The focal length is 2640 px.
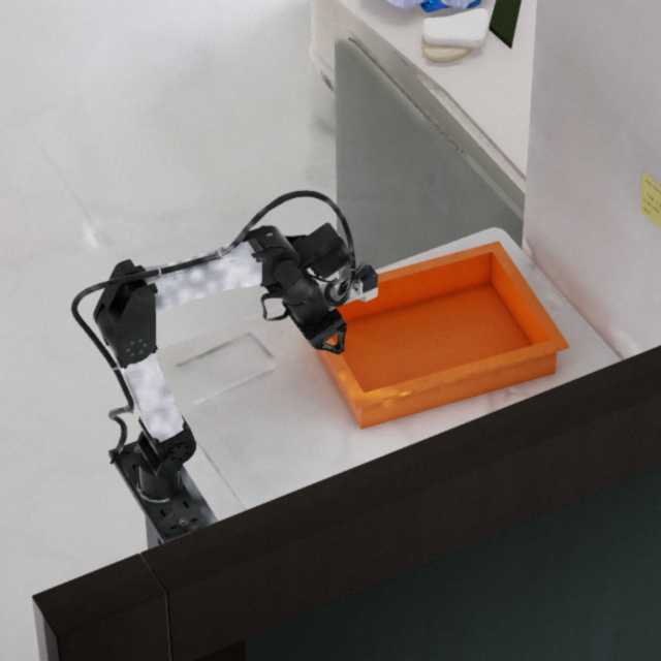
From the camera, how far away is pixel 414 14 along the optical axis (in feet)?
17.308

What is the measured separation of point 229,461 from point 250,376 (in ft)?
0.645

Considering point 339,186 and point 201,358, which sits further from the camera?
point 339,186

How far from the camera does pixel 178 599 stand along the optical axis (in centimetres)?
221.0

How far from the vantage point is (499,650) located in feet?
8.192

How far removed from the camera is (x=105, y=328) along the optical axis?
12.821 ft

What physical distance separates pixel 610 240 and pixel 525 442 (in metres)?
2.033

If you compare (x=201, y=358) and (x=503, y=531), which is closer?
(x=503, y=531)

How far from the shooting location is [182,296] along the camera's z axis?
12.795 ft

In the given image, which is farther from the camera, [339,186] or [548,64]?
[339,186]

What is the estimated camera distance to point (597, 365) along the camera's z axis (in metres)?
4.404

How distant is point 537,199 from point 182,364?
0.671 metres

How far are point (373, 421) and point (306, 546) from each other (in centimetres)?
204.6

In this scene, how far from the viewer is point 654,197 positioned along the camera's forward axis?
4133mm

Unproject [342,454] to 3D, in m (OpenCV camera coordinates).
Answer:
(0.019, 0.200, 4.255)

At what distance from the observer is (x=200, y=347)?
4439 mm

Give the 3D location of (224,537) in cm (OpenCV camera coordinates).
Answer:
(-9.0, 17.6, 224.3)

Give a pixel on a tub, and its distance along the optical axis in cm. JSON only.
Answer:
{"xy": [392, 342], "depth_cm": 443.9}
